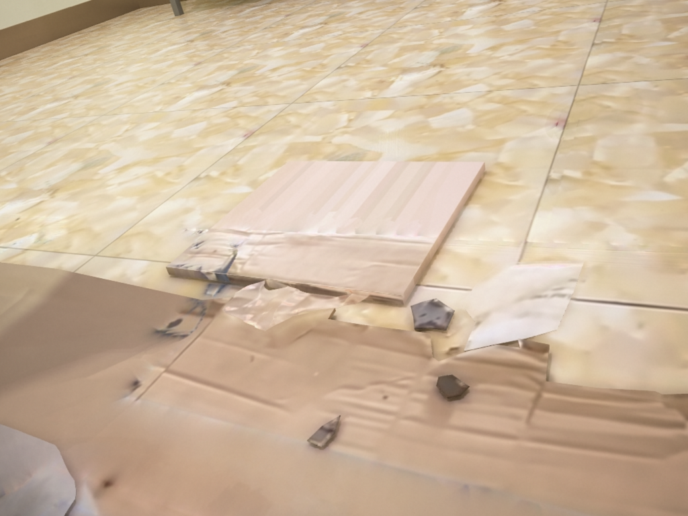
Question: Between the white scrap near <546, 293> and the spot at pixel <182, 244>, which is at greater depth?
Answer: spot at pixel <182, 244>

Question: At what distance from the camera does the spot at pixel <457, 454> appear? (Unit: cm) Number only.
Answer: 36.2

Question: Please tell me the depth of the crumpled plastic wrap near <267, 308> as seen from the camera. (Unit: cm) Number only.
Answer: 52.8

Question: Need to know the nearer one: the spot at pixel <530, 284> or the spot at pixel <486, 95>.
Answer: spot at pixel <530, 284>

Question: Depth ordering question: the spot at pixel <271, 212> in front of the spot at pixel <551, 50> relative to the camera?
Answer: yep

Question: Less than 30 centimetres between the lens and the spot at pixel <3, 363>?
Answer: nope

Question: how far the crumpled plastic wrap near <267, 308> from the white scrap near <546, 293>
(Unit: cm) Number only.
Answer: 24.1

